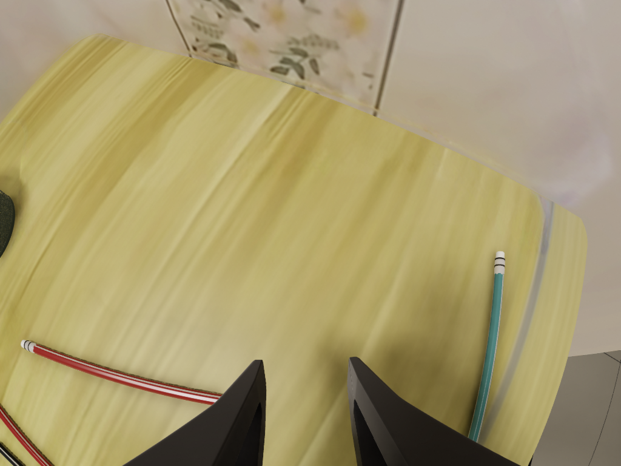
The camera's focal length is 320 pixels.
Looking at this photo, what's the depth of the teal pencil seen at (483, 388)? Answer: Somewhere near 16.9 cm.
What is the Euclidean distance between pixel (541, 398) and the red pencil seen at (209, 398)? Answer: roughly 22.7 cm
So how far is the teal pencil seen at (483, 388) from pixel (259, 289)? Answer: About 15.8 cm apart.
